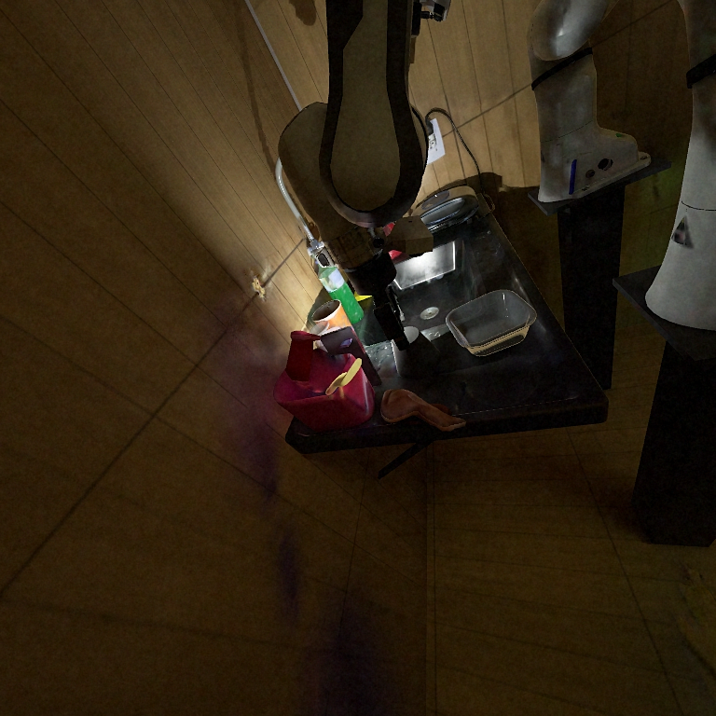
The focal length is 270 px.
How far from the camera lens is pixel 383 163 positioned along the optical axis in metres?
0.228

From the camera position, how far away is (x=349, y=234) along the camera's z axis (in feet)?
1.192

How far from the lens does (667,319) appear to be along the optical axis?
35.8 cm

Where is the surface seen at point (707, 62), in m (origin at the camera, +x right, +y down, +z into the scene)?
(0.312, -0.263, 0.240)

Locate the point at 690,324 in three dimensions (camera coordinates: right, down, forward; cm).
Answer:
(41.9, -4.2, 33.9)

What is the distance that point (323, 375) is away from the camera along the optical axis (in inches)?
21.57

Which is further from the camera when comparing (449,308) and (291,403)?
(449,308)

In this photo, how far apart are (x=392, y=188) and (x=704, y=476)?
0.800m

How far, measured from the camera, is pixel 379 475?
32.56 inches

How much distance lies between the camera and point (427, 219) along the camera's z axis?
0.930 meters

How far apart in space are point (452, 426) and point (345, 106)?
0.378 m

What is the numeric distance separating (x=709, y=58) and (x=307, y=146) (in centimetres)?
37.7

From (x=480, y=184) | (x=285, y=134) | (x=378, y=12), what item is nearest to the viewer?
(x=378, y=12)

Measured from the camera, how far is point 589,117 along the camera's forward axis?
2.012 feet

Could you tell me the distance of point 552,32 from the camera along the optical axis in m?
0.503

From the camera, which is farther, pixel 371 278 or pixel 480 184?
pixel 480 184

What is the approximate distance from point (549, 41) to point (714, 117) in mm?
473
